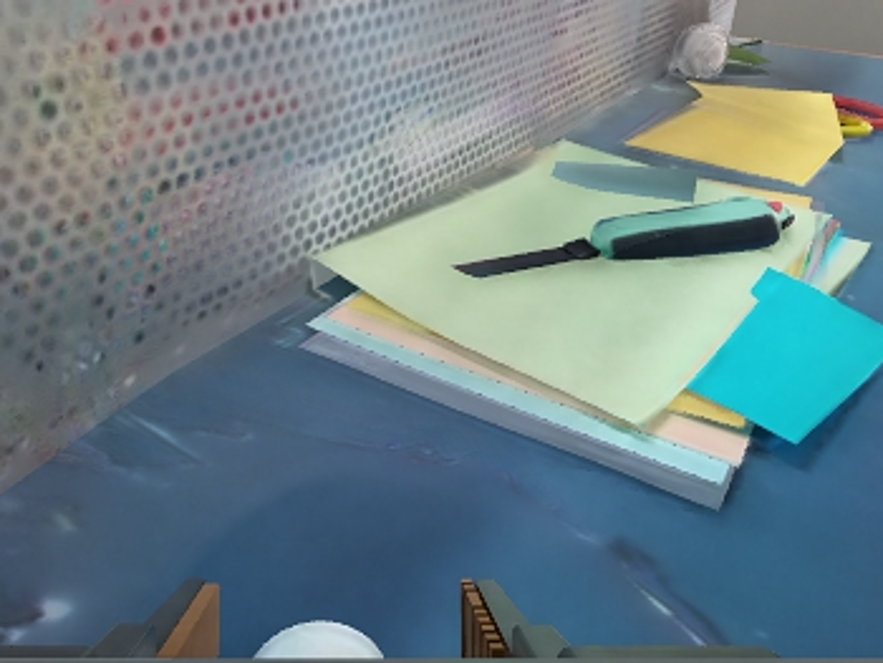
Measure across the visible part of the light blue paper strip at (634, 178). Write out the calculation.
Real span ≈ 10.2 cm
Opposite edges: (555, 168), (696, 186)
Span in pixels = √((696 - 555)² + (186 - 168)²) = 142 px
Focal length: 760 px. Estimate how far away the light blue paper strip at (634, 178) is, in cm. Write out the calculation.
Distance = focal length · real span / span in pixels = 760 · 10.2 / 142 = 54.6 cm
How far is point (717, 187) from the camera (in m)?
0.571
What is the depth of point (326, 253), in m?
0.459
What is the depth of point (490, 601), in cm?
14.3
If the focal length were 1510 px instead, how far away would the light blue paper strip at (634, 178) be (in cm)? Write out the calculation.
Distance = focal length · real span / span in pixels = 1510 · 10.2 / 142 = 108.5 cm
